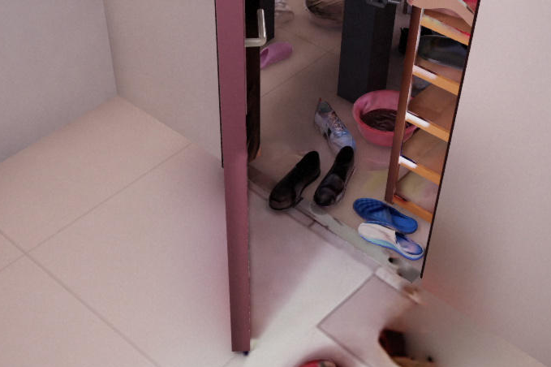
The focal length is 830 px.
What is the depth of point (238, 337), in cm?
241.5
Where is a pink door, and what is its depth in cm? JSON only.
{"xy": [236, 135], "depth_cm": 187.8}
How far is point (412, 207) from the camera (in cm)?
285.5
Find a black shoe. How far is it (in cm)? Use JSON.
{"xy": [300, 174], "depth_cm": 293.4}
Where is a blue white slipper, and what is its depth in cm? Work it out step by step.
Location: (381, 233)
Edge pixels: (360, 224), (423, 252)
Span in the image = √((423 − 360)² + (252 − 224)²) = 69 px
True span ≈ 23.0 cm
Distance from the camera = focal length × true span / span in the image = 830 × 23.0 / 69 = 276.7 cm
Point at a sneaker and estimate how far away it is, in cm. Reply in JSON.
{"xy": [335, 129], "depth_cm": 310.4}
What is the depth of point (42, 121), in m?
3.160
